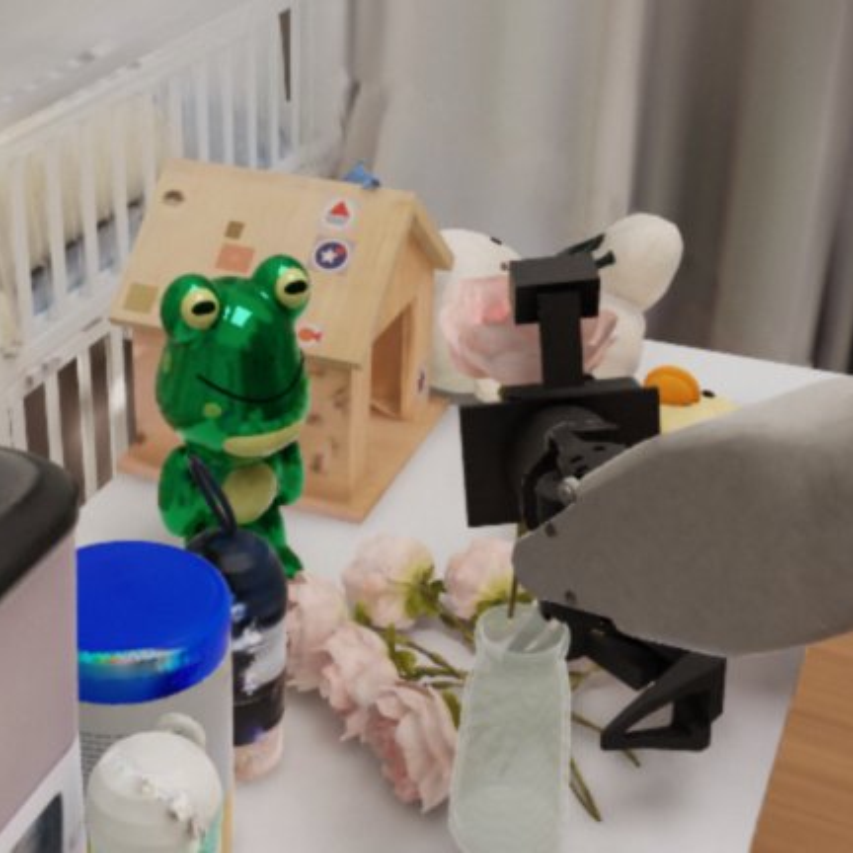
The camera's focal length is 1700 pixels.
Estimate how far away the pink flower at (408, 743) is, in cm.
112.3
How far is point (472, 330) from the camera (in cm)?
92.4
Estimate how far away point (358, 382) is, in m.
1.394
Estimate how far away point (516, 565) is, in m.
0.744
